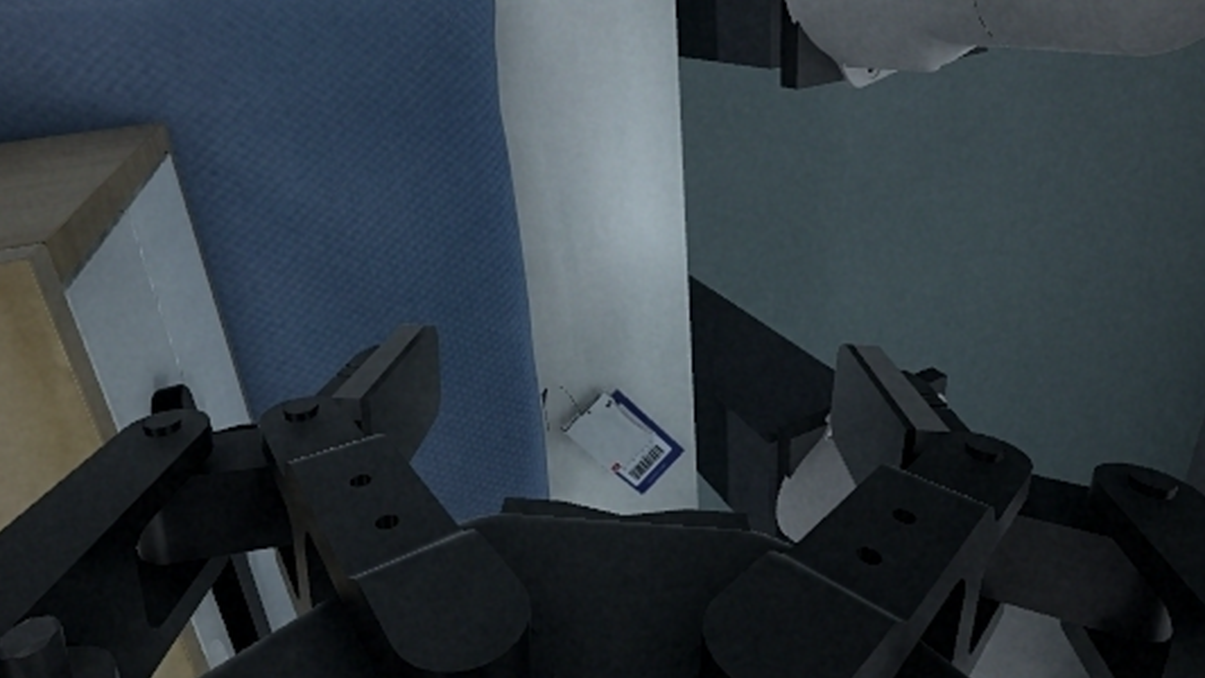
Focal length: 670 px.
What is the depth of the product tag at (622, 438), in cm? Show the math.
Real span ~ 5.9 cm
Edge pixels: (599, 465), (646, 413)
Span in pixels = sqrt((646 - 599)**2 + (465 - 413)**2) = 70 px
Depth = focal length * real span / span in pixels = 670 * 5.9 / 70 = 56.5 cm
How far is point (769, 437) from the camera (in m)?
0.670
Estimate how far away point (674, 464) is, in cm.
61.6
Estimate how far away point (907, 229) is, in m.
1.707
